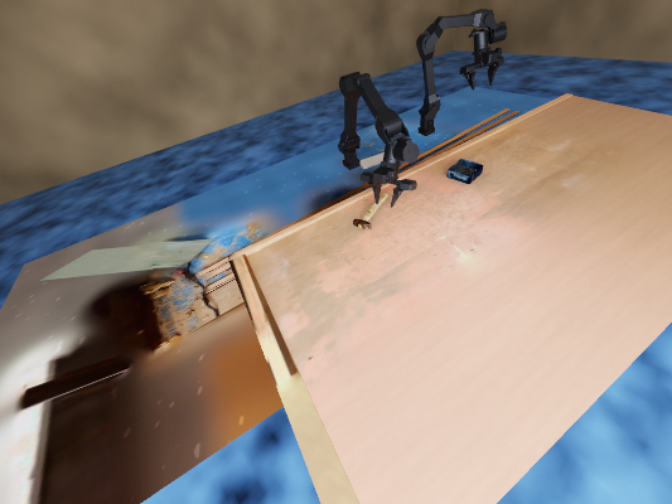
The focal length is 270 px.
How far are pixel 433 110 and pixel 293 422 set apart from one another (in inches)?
53.67

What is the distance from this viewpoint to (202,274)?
1379 millimetres

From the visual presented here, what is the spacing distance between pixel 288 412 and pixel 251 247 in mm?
576

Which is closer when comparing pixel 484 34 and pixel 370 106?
pixel 370 106

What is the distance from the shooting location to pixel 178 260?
1461mm

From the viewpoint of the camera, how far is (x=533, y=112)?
4.301ft

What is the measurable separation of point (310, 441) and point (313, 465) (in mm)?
39

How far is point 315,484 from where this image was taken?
1.640ft

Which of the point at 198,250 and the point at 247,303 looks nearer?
the point at 247,303

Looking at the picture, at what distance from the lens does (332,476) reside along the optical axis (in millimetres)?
502

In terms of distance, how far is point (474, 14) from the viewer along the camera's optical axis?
3.406 ft

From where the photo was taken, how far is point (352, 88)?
34.71 inches

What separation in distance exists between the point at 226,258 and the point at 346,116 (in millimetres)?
906

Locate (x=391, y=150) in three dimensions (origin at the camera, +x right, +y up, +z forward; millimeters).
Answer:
(175, 319, 833)

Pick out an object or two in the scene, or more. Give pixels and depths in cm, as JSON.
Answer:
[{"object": "pale wooden strip", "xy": [298, 393], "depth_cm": 61.4}, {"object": "blue nail tray", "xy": [458, 163], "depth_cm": 109.7}]

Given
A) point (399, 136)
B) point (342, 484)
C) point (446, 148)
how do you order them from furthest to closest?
point (446, 148) > point (399, 136) > point (342, 484)

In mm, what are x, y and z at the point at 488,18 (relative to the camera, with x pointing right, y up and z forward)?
(614, 941, 1037)

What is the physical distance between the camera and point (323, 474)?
0.507 m
